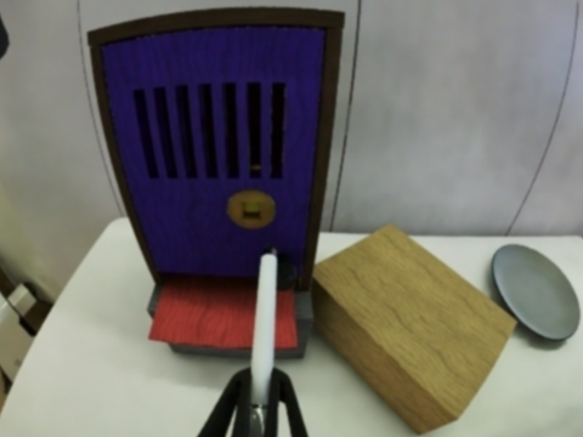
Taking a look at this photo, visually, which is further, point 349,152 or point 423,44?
point 349,152

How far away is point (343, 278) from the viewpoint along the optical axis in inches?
11.19

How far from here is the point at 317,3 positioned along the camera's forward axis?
0.251 metres

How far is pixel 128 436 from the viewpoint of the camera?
184 millimetres

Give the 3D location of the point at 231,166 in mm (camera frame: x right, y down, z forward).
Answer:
(-73, -62, 321)

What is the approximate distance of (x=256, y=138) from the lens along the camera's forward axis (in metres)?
0.300

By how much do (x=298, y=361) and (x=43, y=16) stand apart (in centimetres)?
63.8

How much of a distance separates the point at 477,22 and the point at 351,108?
231 millimetres

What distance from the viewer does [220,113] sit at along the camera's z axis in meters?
0.145

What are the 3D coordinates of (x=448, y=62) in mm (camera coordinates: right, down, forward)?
(215, -206, 283)

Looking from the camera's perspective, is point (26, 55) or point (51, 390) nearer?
point (51, 390)

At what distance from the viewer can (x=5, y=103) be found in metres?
0.298

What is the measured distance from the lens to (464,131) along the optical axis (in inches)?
13.48

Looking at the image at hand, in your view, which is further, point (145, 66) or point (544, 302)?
point (544, 302)

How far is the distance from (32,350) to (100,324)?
4.86 inches

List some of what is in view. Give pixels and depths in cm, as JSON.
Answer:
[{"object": "gray plate", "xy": [548, 312], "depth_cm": 30.3}, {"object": "block", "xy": [384, 338], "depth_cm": 22.7}, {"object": "white pen", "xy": [264, 304], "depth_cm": 12.4}, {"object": "closet", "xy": [202, 77], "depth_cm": 13.1}]

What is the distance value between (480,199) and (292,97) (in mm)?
442

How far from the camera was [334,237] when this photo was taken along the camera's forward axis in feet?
1.501
